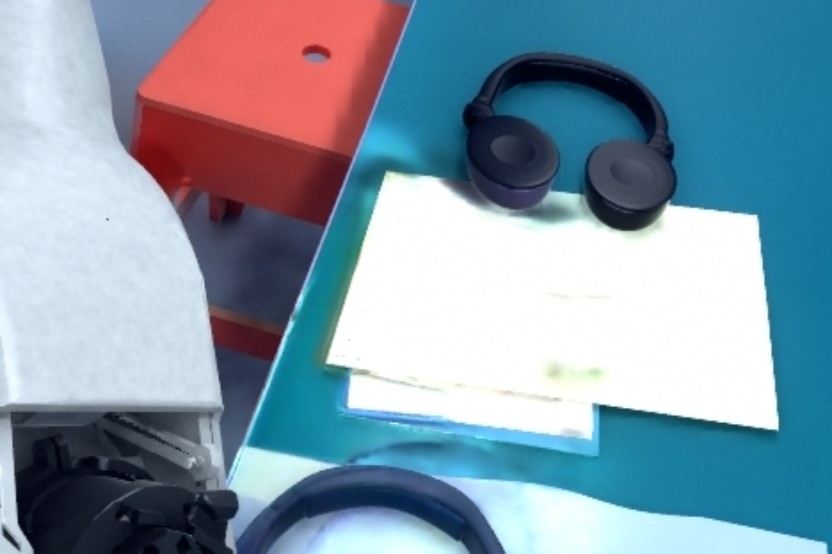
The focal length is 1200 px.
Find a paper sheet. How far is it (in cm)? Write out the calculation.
Position in the image: (443, 244)
Edges: (357, 264), (767, 323)
Apparent span = √((767 − 357)² + (323 − 264)²) = 414 px
Physical span ≈ 28.2 cm
Depth = focal length × physical span / apparent span = 1200 × 28.2 / 414 = 81.7 cm
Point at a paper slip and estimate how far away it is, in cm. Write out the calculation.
Position in the image: (582, 430)
Edges: (345, 390), (599, 430)
Apparent span = √((599 − 345)² + (430 − 390)²) = 257 px
Physical span ≈ 15.5 cm
Depth = focal length × physical span / apparent span = 1200 × 15.5 / 257 = 72.4 cm
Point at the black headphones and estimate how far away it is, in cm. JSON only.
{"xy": [633, 185], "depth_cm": 87.5}
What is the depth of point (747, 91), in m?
1.042
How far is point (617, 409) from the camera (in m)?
0.752
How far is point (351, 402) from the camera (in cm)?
71.1
